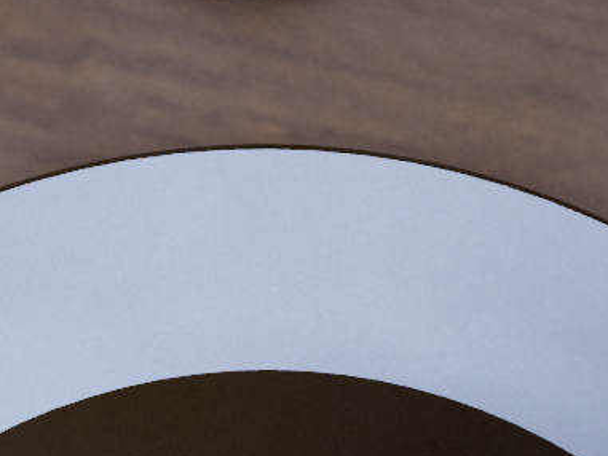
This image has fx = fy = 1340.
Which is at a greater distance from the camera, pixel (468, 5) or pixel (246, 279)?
Pixel (468, 5).
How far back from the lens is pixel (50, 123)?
232mm.
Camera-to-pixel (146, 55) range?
236mm.
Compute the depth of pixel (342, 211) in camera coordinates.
218mm.
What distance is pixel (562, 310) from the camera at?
210mm.
